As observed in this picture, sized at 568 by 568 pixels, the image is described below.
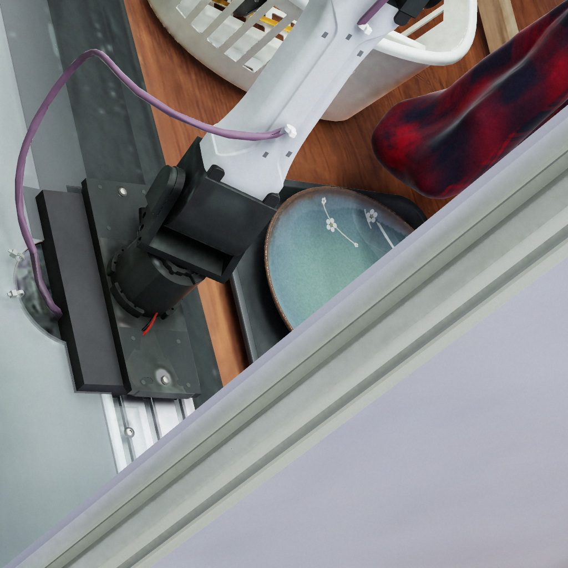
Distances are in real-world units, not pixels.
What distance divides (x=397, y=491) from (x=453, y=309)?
15.43 inches

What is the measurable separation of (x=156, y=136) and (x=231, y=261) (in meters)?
0.23

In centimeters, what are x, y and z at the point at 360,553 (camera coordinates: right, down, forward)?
(5.6, 19.6, 156.1)

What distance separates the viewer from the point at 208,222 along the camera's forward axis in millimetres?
1703

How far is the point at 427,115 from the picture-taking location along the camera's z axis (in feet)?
6.30

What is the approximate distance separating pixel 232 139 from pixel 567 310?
1.658ft

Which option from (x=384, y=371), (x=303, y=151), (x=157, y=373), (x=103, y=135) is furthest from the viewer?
(x=303, y=151)

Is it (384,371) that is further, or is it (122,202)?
(122,202)

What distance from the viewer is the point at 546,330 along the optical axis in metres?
1.25

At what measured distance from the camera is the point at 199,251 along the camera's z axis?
1.74m

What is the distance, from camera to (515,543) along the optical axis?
1.63 metres

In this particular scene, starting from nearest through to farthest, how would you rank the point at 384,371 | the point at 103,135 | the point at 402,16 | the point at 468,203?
the point at 468,203 < the point at 384,371 < the point at 402,16 < the point at 103,135

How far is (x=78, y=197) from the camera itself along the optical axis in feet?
5.94

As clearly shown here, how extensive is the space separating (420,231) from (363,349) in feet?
0.25

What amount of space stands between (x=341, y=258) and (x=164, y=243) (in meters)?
0.29

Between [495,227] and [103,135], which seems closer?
[495,227]

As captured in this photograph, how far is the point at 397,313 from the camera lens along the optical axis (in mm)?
1101

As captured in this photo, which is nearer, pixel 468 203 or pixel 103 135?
pixel 468 203

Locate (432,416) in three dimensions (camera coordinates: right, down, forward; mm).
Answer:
(93, 83, 1337)

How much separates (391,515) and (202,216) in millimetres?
326

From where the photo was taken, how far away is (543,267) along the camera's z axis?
1063 mm

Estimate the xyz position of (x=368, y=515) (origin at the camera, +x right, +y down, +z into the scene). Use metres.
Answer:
(0.058, 0.160, 1.484)

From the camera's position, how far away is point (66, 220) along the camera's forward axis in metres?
1.79
